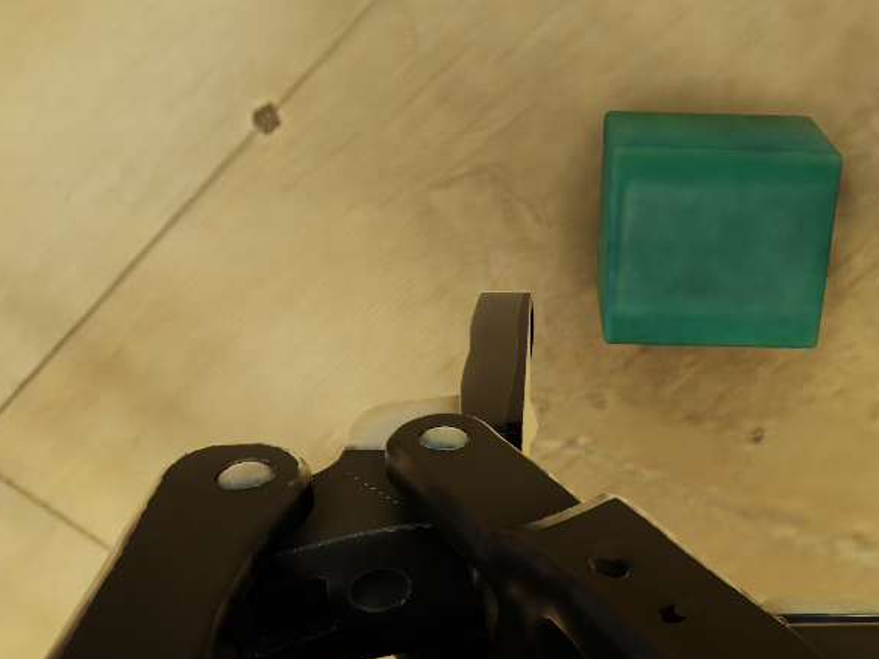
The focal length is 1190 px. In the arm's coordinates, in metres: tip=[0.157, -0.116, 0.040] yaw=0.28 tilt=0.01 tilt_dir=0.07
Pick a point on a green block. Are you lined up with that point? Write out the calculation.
Green block: at (763, 208)
Spot straight below the gripper: (727, 228)
Error right in the picture: about 0.006 m
Error up in the picture: about 0.003 m
Picture right, in the arm's axes = (cos(yaw), sin(yaw)) = (cos(0.28), sin(0.28)) = (0.961, 0.276)
Picture up, in the arm's axes = (-sin(yaw), cos(yaw)) = (-0.276, 0.961)
Move = error right * picture right + error up * picture up = 0.006 * (0.961, 0.276) + 0.003 * (-0.276, 0.961) = (0.005, 0.005) m
Goal = tip + move = (0.157, -0.116) + (0.005, 0.005) = (0.162, -0.111) m
Distance to move = sqrt(0.005^2 + 0.005^2) = 0.007 m
Lined up (within 0.02 m)? 0.007 < 0.02, so yes
